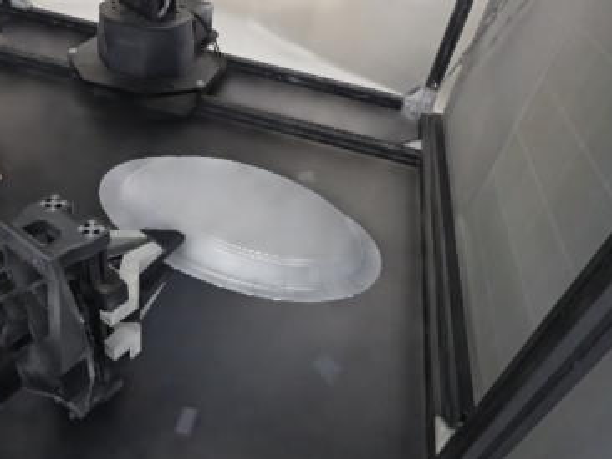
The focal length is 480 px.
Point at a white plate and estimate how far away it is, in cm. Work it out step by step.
Location: (275, 232)
Opposite edges: (102, 181), (379, 273)
Apparent size = sqrt((379 - 102)^2 + (273 - 181)^2) = 292 px
Real size ≈ 25.7 cm
Depth = focal length * real size / apparent size = 480 * 25.7 / 292 = 42.2 cm
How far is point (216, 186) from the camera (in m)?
0.447
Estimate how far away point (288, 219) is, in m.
0.428
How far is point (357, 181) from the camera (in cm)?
60.3
